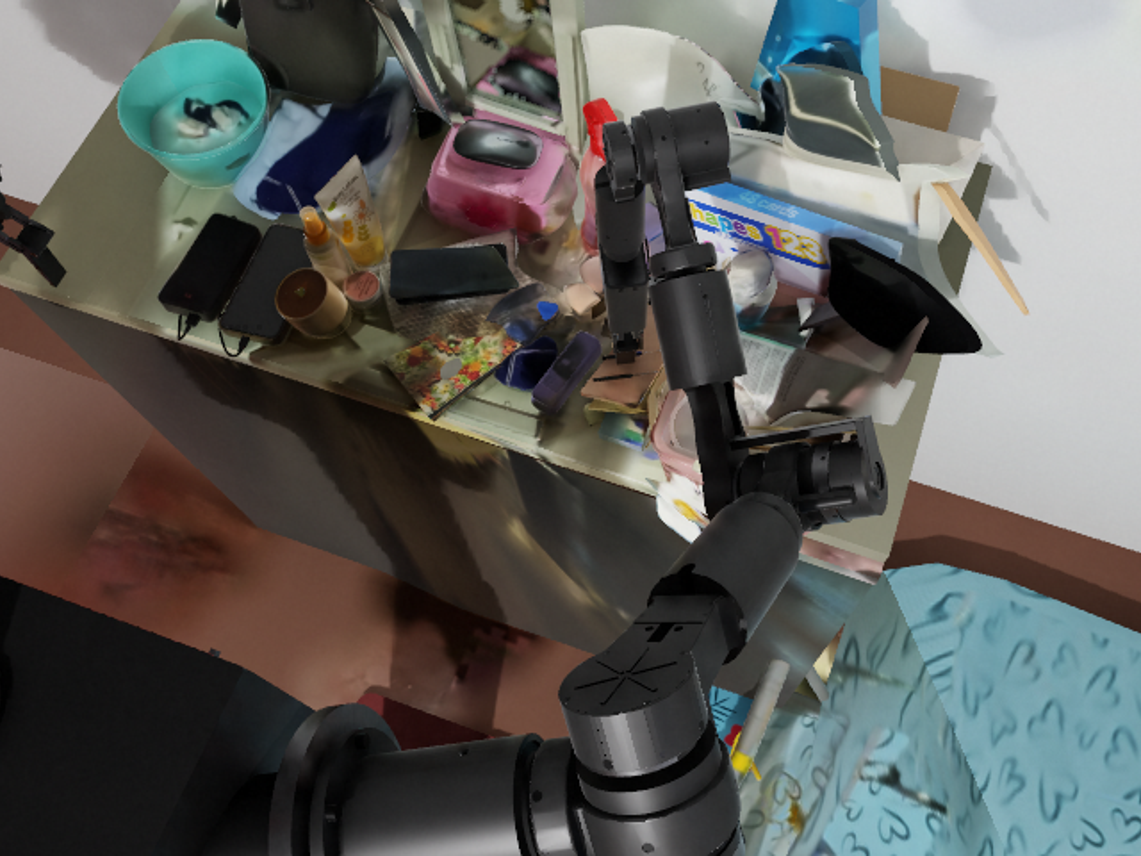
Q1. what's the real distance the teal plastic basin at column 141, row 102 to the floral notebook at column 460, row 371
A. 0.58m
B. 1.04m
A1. A

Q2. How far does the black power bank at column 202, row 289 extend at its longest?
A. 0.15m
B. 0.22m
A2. A

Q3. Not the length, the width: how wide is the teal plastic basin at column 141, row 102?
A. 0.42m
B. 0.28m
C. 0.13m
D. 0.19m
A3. D

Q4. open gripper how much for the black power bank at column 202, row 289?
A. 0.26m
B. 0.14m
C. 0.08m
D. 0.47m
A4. C

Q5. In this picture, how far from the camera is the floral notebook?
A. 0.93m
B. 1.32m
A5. B

